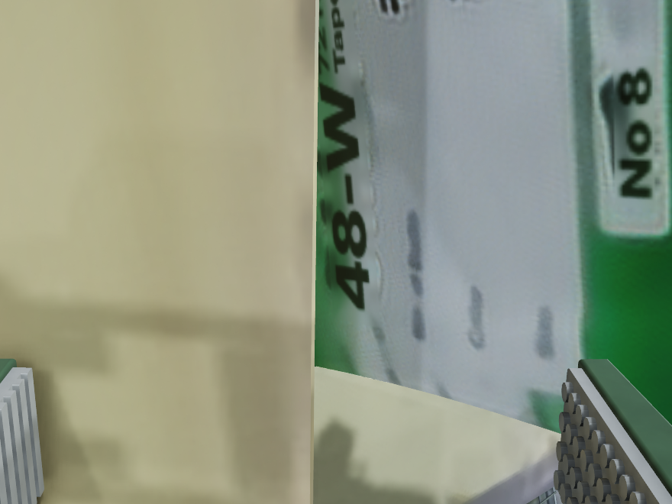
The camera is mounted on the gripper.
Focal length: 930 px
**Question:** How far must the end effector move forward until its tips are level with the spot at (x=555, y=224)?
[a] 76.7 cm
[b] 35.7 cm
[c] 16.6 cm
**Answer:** c

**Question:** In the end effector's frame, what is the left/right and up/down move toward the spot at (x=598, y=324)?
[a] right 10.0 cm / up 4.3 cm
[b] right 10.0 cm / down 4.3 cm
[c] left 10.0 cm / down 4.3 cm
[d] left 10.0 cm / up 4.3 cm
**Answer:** b

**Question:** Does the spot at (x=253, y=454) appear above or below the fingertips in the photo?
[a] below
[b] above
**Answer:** a

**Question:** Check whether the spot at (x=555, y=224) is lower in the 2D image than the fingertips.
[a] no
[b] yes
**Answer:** a

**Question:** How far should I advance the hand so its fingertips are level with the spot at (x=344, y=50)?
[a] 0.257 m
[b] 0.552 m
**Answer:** a

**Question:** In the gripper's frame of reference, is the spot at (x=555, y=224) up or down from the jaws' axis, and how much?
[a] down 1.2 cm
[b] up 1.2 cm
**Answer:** a

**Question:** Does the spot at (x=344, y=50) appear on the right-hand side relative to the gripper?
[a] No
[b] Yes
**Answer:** b

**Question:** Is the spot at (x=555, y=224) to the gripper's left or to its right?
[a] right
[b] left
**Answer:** a

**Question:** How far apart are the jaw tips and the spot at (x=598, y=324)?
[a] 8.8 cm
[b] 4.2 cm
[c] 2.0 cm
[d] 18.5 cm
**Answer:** d

